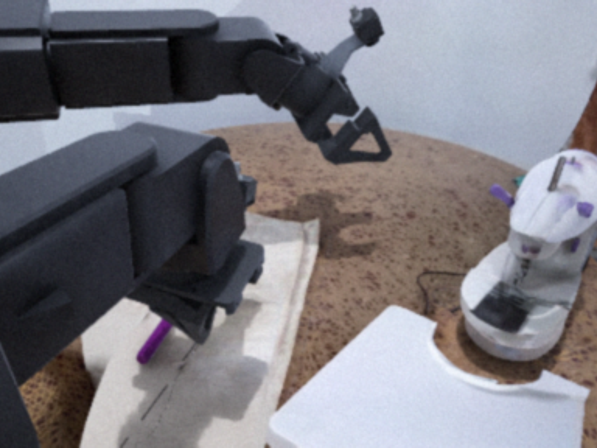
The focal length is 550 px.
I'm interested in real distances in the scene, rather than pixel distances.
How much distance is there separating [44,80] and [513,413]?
1.586 feet

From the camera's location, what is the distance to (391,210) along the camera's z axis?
780 millimetres

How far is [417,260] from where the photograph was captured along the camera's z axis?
2.231ft

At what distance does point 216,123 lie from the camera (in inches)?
43.16

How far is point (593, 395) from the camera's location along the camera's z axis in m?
0.512

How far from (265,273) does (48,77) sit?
30.5cm

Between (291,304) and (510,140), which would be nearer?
(291,304)

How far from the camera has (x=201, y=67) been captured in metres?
0.513

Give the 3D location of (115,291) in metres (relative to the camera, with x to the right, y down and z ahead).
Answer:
(-0.095, 0.035, 0.283)

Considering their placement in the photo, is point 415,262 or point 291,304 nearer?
point 291,304

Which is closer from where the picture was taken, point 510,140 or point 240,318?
point 240,318

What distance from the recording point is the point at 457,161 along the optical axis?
3.069ft

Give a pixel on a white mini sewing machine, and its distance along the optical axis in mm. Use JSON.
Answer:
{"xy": [504, 321], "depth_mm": 497}

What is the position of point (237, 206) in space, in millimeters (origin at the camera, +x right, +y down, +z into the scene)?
(-44, -13, 386)

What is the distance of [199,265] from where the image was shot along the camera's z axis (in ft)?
1.220

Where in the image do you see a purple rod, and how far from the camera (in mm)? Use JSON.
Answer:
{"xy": [156, 343], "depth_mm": 514}

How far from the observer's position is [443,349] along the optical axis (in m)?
0.552

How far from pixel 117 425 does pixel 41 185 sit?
27.3 cm

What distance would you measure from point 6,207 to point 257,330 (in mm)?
353
